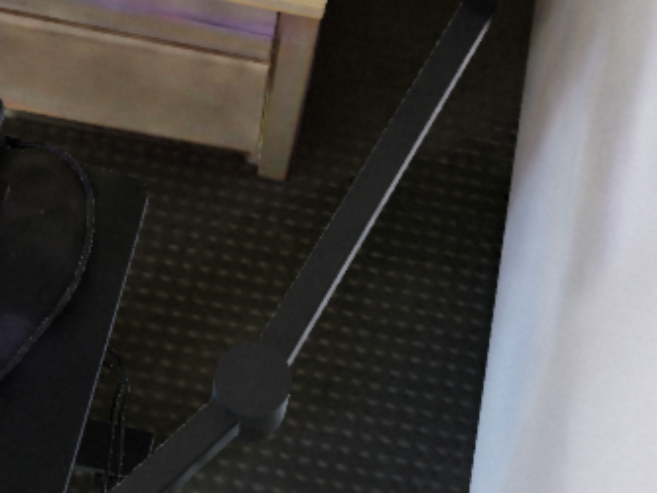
(1) How far back from the lens is the desk drawer @ column 150, row 101 (m)?
Solution: 2.20 meters
(2) How far back from the lens is the spot at pixel column 198, row 302 (m)?
Solution: 2.28 meters
(3) How far back from the lens is the spot at pixel column 194, row 391 (m)?
Solution: 2.23 meters
